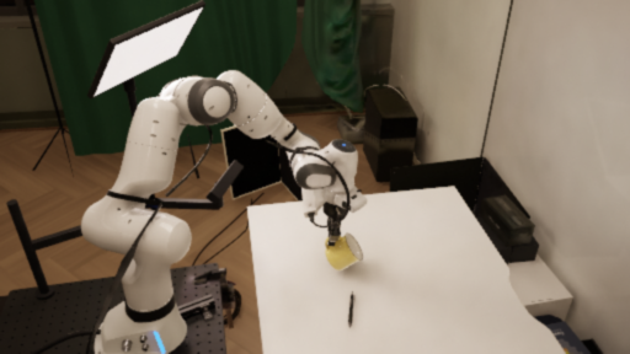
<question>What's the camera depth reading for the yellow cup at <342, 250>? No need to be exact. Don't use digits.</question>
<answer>one hundred seventy centimetres</answer>
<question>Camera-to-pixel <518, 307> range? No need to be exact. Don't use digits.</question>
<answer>one hundred sixty-three centimetres</answer>
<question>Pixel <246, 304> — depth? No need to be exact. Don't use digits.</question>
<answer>two hundred sixty-two centimetres</answer>
